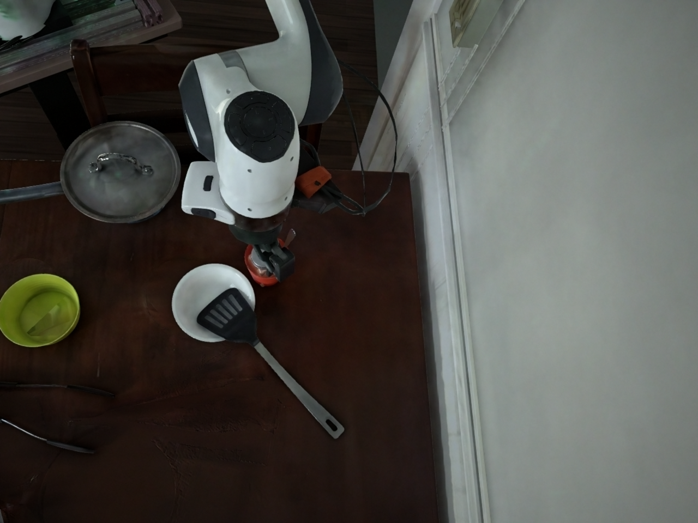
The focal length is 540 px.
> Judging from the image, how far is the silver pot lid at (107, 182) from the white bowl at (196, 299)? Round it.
Approximately 25 centimetres.
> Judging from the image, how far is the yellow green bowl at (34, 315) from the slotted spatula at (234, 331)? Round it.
Approximately 34 centimetres.
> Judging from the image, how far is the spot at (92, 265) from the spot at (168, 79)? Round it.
Approximately 35 centimetres.
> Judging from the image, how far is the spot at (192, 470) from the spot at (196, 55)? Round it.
Approximately 68 centimetres.
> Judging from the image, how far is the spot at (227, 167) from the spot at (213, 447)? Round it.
Approximately 53 centimetres.
